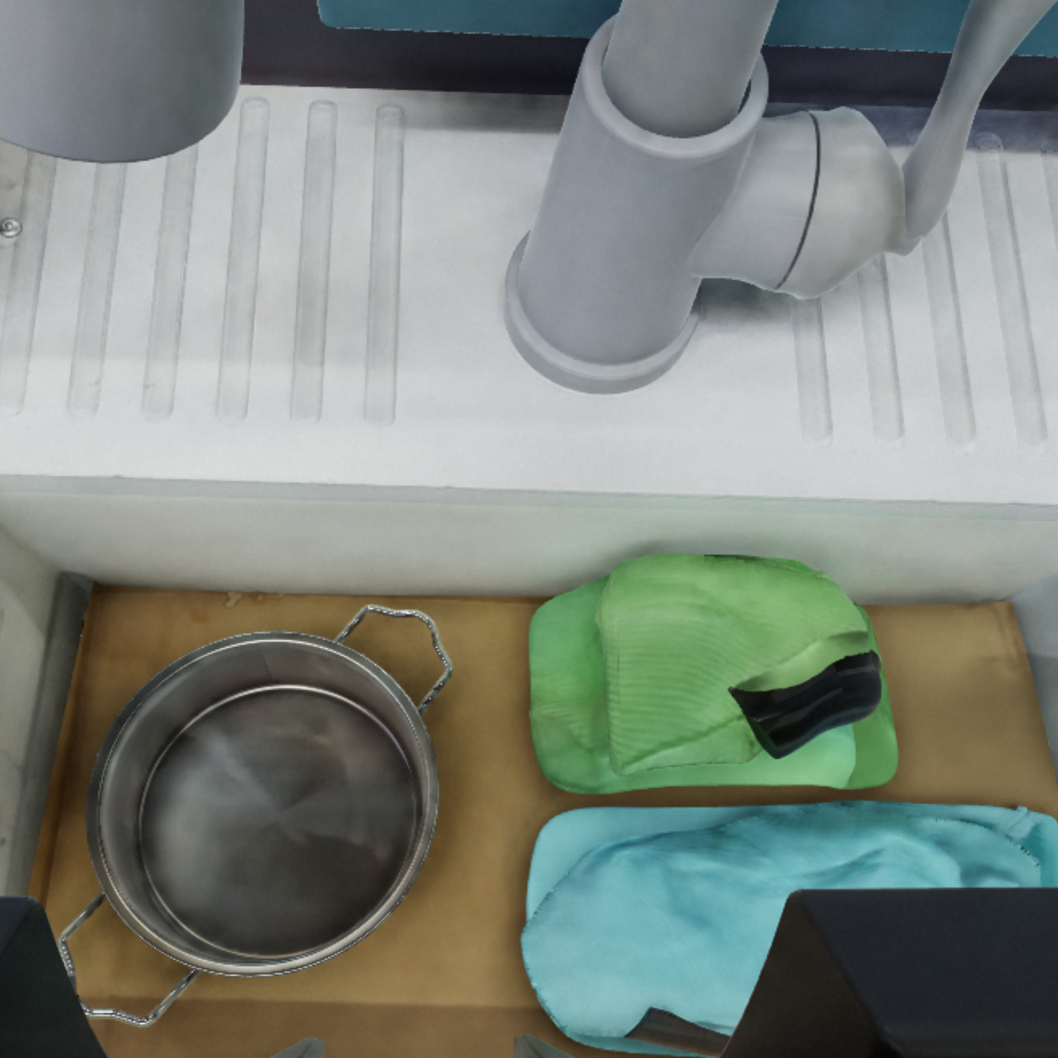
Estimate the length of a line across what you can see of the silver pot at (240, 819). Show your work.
Actual span ≈ 9.8 cm
Edges: (198, 648), (313, 967)
Span in pixels = sqrt((313 - 198)^2 + (967 - 648)^2) = 339 px
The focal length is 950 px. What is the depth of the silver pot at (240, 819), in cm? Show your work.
Distance = focal length * actual span / span in pixels = 950 * 9.8 / 339 = 27.5 cm
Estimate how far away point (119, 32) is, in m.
0.092
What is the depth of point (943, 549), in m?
0.283
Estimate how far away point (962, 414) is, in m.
0.243
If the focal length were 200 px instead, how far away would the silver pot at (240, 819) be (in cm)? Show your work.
Distance = focal length * actual span / span in pixels = 200 * 9.8 / 339 = 5.8 cm
